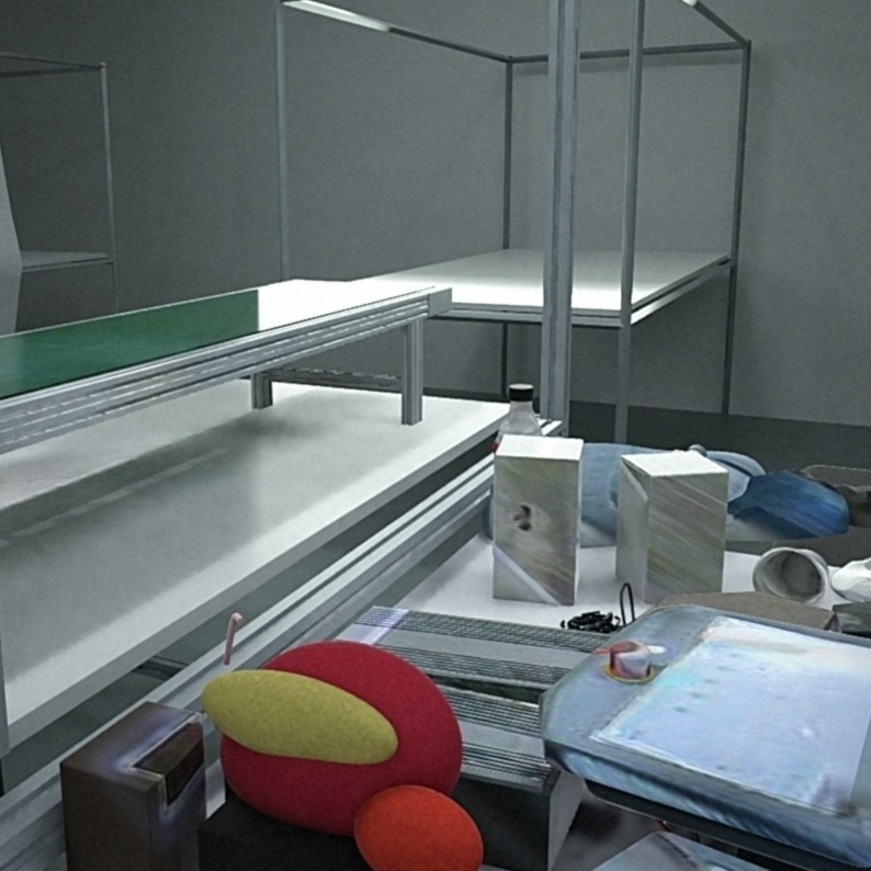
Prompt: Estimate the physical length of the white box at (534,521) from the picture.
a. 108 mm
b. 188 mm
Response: b.

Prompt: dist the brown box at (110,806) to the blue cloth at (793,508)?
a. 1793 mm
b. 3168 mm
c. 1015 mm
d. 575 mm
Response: c.

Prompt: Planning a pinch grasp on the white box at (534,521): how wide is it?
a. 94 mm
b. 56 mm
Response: a.

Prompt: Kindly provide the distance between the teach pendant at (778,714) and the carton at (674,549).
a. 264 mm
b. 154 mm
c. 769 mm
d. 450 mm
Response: d.

